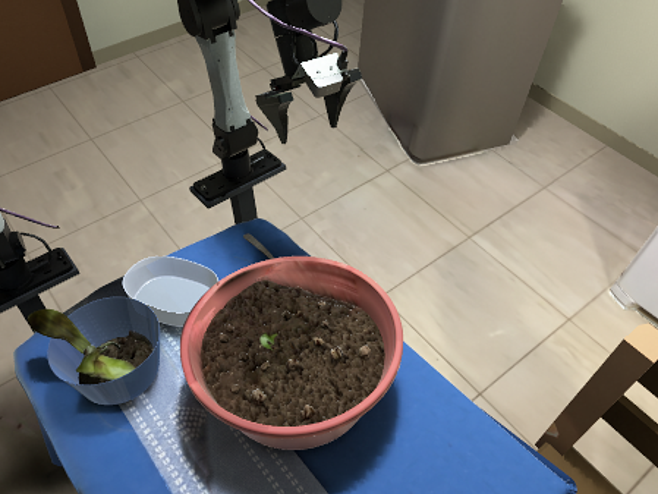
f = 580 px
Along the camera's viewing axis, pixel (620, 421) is 42.9 inches out.
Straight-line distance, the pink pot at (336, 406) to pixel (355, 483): 4.3 inches.
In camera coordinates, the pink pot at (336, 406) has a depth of 32.1 inches.
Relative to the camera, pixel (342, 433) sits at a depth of 33.6 inches.
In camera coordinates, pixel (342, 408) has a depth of 32.0 inches.
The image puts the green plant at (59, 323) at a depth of 35.8 inches.
